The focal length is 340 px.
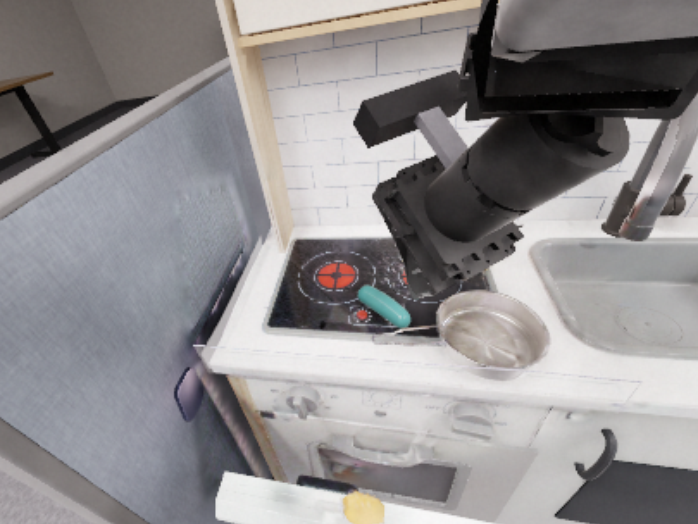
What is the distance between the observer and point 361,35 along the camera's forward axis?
39.8 centimetres

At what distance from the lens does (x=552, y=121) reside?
18.0cm

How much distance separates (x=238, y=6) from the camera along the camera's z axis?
1.073 ft

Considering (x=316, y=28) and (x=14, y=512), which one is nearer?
(x=316, y=28)

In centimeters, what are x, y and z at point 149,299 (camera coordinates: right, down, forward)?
(-24.8, 4.3, 37.9)

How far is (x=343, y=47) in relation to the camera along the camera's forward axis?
15.97 inches

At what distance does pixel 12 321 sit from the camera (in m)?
0.22

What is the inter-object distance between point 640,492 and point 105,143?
2.339 ft

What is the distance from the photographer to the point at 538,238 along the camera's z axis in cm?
52.1

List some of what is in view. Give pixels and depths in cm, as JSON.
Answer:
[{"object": "teal green cylinder", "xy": [397, 318], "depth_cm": 39.1}, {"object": "oven knob", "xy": [469, 414], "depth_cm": 37.8}, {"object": "silver metal pan", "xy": [502, 330], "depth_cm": 39.8}]

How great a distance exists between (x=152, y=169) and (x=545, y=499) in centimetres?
67.7

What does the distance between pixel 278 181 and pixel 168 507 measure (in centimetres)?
46.7

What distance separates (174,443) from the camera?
1.437 feet

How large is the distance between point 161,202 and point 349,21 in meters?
0.30

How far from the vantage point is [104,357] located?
1.025 ft

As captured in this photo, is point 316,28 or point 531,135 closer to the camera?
point 531,135

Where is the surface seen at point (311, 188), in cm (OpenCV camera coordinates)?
(-6.9, -12.0, 53.3)

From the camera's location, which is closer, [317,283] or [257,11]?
[257,11]
